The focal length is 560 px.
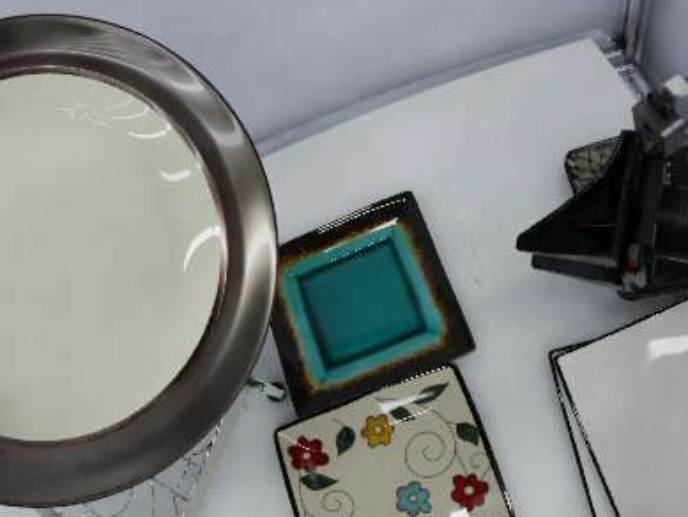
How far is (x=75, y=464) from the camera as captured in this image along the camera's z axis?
217 mm

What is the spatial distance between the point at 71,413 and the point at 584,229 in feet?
1.131

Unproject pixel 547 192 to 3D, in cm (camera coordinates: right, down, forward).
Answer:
(23.8, -8.3, 63.3)

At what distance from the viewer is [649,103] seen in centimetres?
39.5

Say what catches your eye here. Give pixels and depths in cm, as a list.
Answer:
- teal square plate (382, 268): 64.1 cm
- beige square plate (391, 468): 54.0 cm

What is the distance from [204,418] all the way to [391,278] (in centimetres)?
40.4

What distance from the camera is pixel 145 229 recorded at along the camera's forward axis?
0.271 m

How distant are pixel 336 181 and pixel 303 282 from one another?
0.145 m

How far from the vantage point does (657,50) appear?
67.3cm

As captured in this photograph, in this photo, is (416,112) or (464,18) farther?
(416,112)

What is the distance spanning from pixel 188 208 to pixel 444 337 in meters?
0.369

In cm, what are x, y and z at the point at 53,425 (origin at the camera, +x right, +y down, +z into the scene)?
(-13.3, 7.0, 22.3)

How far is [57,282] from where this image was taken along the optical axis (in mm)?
240

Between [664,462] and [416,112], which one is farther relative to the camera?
[416,112]

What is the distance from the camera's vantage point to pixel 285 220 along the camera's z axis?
0.720 metres

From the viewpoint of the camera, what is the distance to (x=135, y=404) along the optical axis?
24.4 cm

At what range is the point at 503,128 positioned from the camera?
68.5 cm
